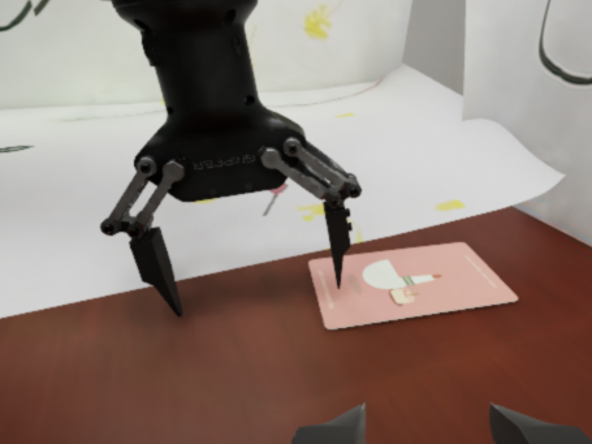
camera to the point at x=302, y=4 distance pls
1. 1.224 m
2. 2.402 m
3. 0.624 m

3

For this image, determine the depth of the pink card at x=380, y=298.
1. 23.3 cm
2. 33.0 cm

2

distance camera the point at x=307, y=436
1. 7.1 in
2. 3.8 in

2

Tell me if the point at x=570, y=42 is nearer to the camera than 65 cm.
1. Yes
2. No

1

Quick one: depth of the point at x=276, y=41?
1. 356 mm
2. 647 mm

2

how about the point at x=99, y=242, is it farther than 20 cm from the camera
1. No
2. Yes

2

